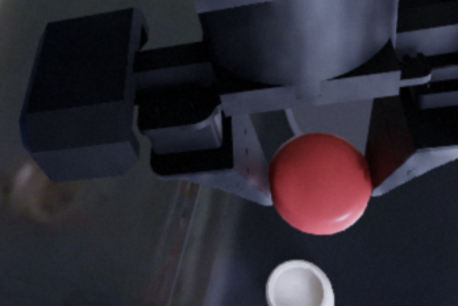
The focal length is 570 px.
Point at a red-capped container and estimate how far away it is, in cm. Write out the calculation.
Location: (305, 186)
Endpoints: (268, 183), (371, 183)
Apparent size = 371 - 268 = 103 px
Actual size ~ 4.0 cm
Distance from the camera = focal length * actual size / apparent size = 570 * 4.0 / 103 = 22.1 cm
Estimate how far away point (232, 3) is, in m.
0.135
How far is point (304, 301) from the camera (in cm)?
34.4
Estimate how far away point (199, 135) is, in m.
0.188
